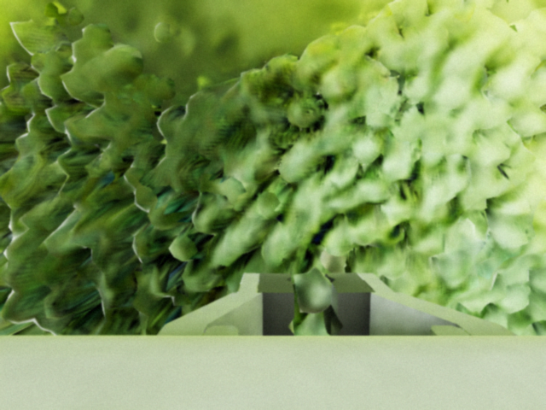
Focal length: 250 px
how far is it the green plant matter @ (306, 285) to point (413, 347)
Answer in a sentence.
The distance separating the green plant matter @ (306, 285) and point (413, 347) is roughly 4.5 centimetres.
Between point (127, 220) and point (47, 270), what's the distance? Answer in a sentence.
The 3D distance between point (127, 220) and point (47, 270) comes to 3.3 centimetres.
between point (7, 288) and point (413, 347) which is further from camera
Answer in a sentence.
Measured from the camera, the farther of point (7, 288) and point (413, 347) is point (7, 288).
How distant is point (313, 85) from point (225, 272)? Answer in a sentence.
The distance separating point (225, 272) and point (313, 85) is roughly 8.3 centimetres.
